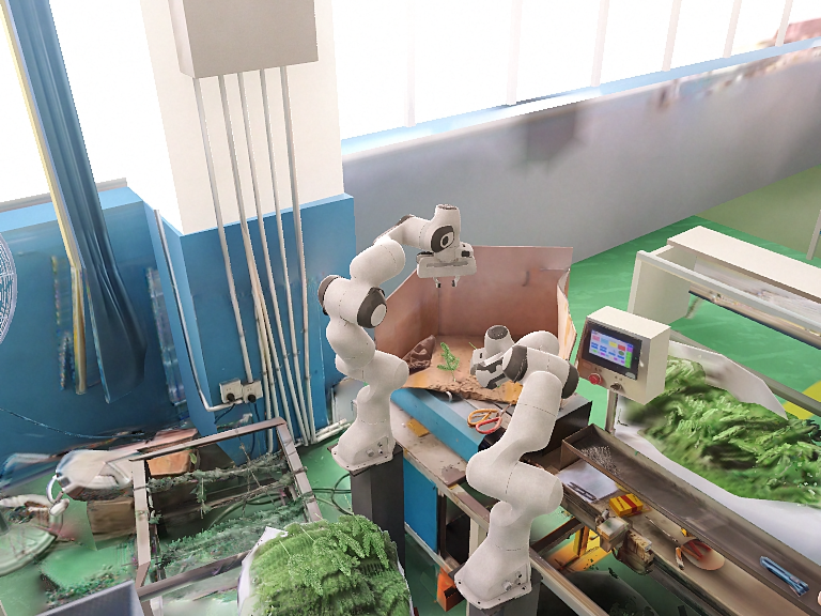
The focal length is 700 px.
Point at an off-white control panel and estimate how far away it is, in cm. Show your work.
Pixel: (621, 340)
Endpoints: (580, 340), (665, 368)
Size in pixels = sqrt((665 - 580)**2 + (368 - 340)**2) = 89 px
Actual size ~ 29.2 cm
Depth = focal length * actual size / size in pixels = 700 * 29.2 / 89 = 229.7 cm
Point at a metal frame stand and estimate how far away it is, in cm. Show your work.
Pixel: (156, 587)
Endpoints: (136, 541), (305, 467)
Size in pixels = sqrt((305 - 136)**2 + (541 - 467)**2) = 184 px
Actual size ~ 64.8 cm
Depth = focal length * actual size / size in pixels = 700 * 64.8 / 184 = 246.5 cm
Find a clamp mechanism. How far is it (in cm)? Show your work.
Pixel: (643, 565)
Endpoints: (595, 519), (652, 560)
Size in pixels = sqrt((652 - 595)**2 + (560 - 519)**2) = 70 px
Actual size ~ 20.5 cm
Depth = focal length * actual size / size in pixels = 700 * 20.5 / 70 = 205.0 cm
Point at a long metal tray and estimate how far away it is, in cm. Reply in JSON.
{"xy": [671, 495], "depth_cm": 217.8}
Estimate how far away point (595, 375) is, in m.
2.40
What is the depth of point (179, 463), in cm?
292.2
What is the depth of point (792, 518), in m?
2.44
